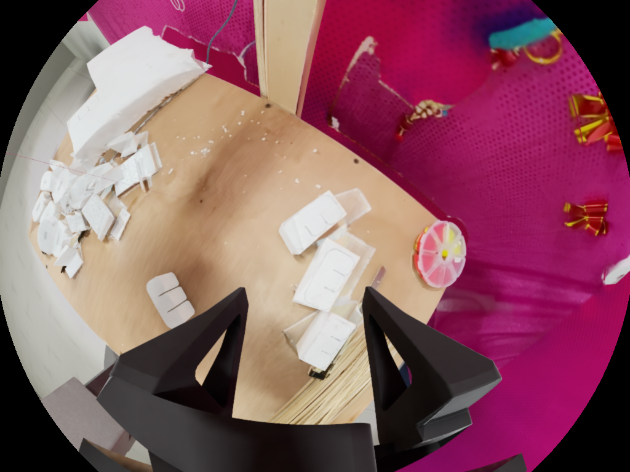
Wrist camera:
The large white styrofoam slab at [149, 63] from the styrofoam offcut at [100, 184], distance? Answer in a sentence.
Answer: I'd say 21.1 cm.
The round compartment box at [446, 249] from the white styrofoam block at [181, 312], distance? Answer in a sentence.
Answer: I'd say 39.9 cm.
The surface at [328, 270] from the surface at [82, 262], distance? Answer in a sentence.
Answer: I'd say 42.5 cm.
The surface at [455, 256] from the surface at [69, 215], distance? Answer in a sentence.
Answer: I'd say 66.8 cm.
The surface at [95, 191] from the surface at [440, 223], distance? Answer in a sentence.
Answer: I'd say 54.2 cm.
